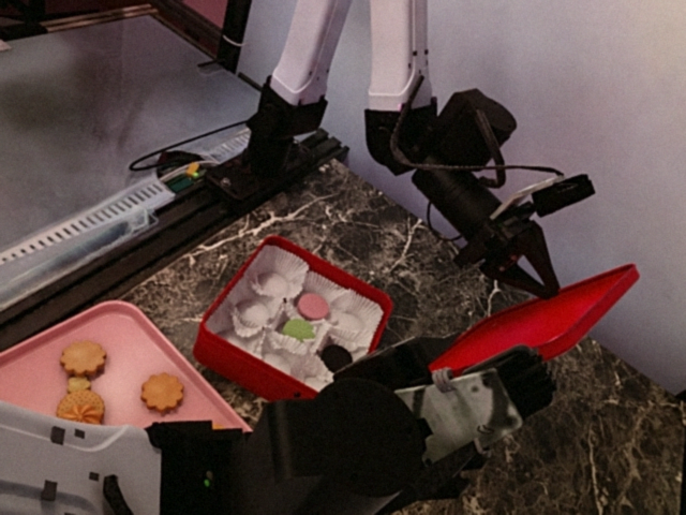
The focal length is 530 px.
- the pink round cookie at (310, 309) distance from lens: 68.2 centimeters
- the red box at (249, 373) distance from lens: 57.6 centimeters
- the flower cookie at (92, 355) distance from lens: 54.5 centimeters
